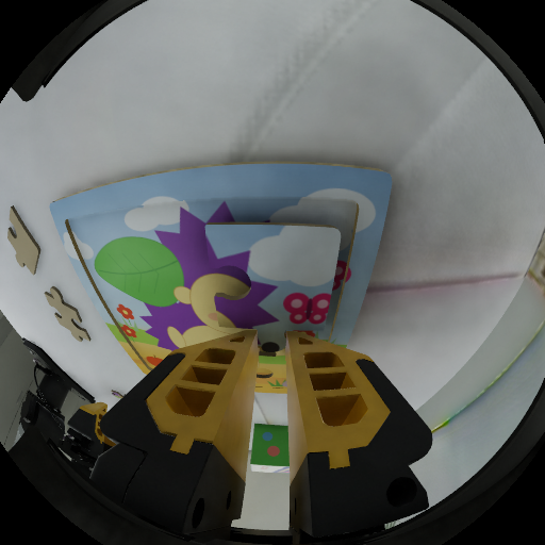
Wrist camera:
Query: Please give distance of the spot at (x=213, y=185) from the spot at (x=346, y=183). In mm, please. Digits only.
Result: 41
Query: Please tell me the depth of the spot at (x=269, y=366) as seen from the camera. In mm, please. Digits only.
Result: 122
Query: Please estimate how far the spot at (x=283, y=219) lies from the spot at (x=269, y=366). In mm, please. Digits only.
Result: 88
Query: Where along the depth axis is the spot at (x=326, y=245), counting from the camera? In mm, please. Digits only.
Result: 67
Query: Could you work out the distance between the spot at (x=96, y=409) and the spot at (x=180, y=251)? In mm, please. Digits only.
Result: 295
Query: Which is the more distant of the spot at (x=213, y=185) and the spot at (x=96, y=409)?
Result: spot at (x=96, y=409)
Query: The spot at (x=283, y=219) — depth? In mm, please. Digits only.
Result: 72
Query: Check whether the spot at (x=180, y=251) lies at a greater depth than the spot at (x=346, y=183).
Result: Yep
